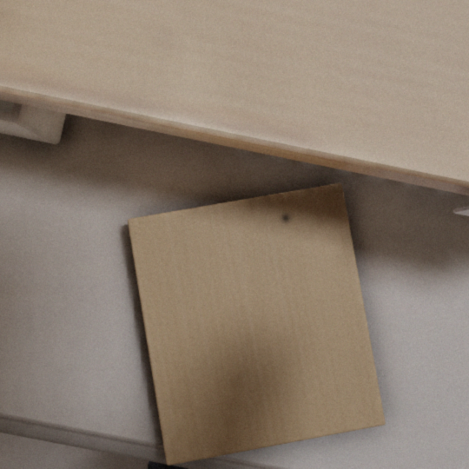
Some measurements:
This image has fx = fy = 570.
How wide is the small light wooden block where the fingers would close on it (cm)? Roughly is fine. Tell me briefly.
Answer:
I'd estimate 7 cm.
Estimate how far from the lens the small light wooden block is. Use cm. Roughly is fine. Tell me briefly.
Answer:
It's roughly 19 cm from the lens.
